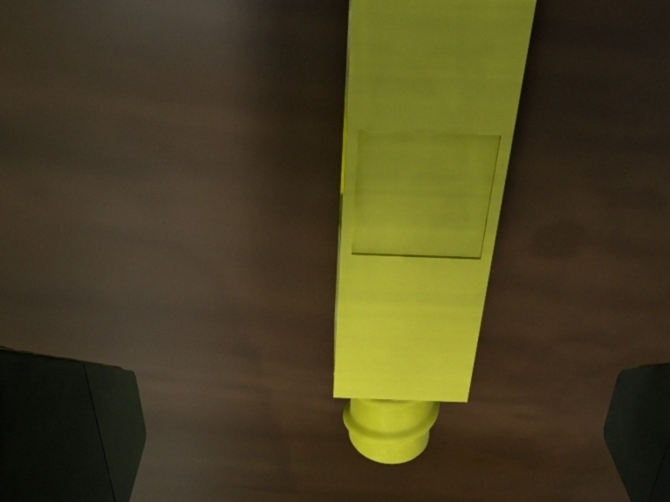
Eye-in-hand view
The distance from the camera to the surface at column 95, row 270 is 17.7cm.
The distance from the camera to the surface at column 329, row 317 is 18.4cm.
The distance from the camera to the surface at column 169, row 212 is 16.9cm.
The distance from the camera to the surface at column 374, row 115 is 12.5cm.
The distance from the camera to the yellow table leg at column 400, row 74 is 12.2cm.
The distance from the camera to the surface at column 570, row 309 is 18.2cm.
